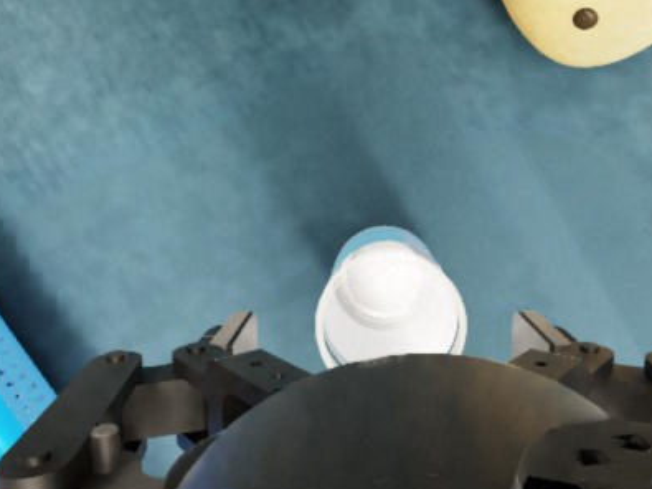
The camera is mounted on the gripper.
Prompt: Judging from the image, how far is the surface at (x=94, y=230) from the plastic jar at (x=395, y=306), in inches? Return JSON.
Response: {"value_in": 7.2}

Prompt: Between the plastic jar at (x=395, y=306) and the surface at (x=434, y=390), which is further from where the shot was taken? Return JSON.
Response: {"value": "plastic jar at (x=395, y=306)"}

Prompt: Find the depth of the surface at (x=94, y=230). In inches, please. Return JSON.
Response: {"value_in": 12.8}

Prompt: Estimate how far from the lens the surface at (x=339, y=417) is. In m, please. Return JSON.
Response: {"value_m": 0.060}

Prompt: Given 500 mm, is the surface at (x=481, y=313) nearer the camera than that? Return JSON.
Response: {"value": true}

